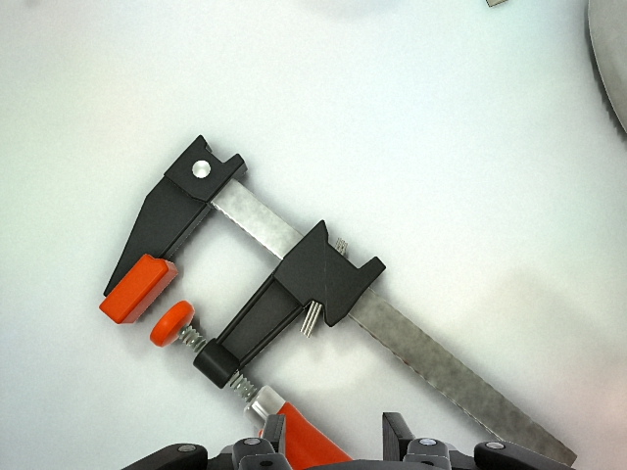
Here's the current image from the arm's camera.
Is the surface at x=45, y=35 more distant from the camera than 70 cm?
no
Is the surface at x=345, y=148 more distant from the camera than 60 cm?
no
Is the surface at x=298, y=287 more distant from the camera than 10 cm?
yes
Is the surface at x=292, y=114 more distant from the camera than 20 cm?
yes
Is the surface at x=104, y=185 more distant from the camera than 20 cm?
yes
Is the surface at x=532, y=22 more distant from the camera than 18 cm?
yes
